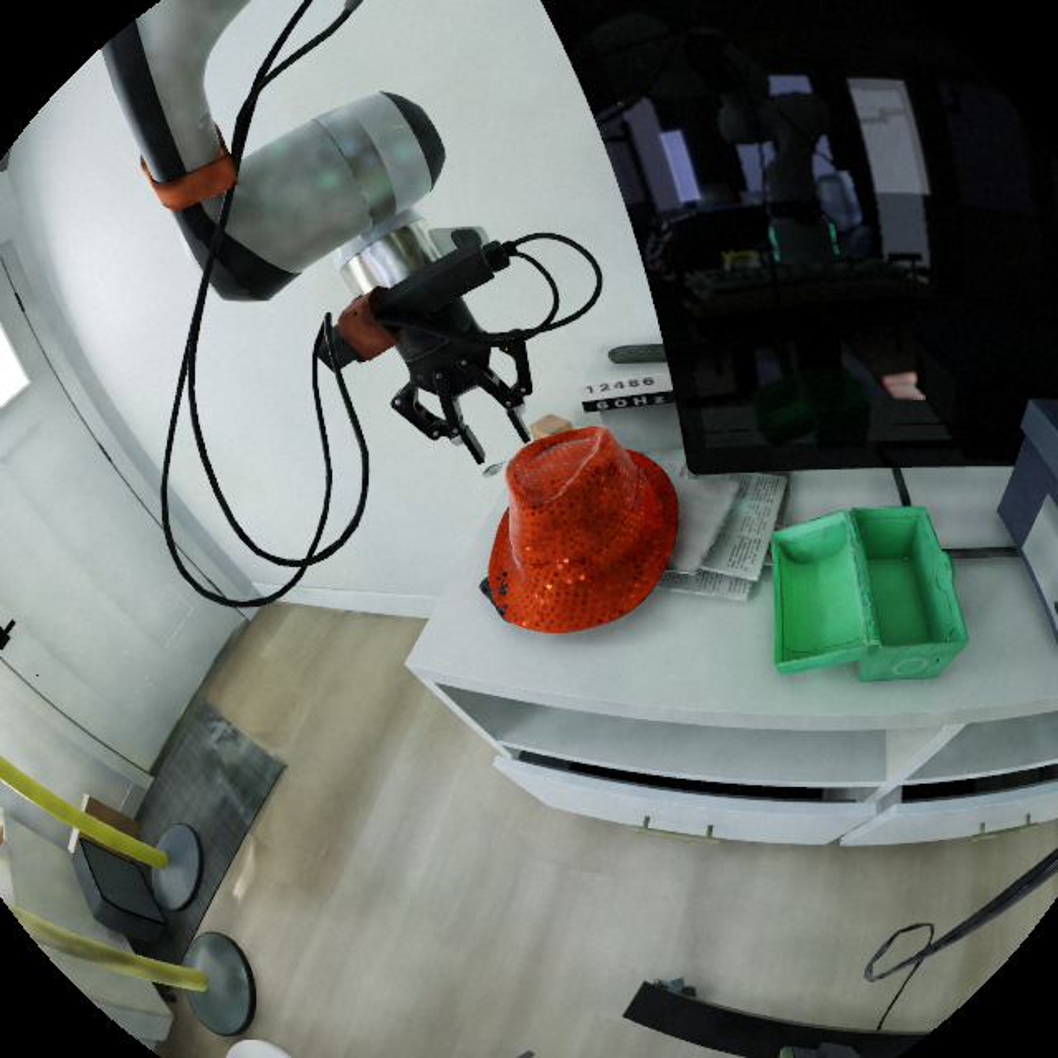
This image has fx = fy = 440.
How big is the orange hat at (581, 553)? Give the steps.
True size ≈ 20.3 cm
Endpoints: (568, 633), (604, 428)
Apparent size = sqrt((604 - 568)^2 + (633 - 428)^2) = 208 px
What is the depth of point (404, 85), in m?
0.382
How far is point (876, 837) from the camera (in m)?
0.391
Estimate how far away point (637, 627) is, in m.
0.390
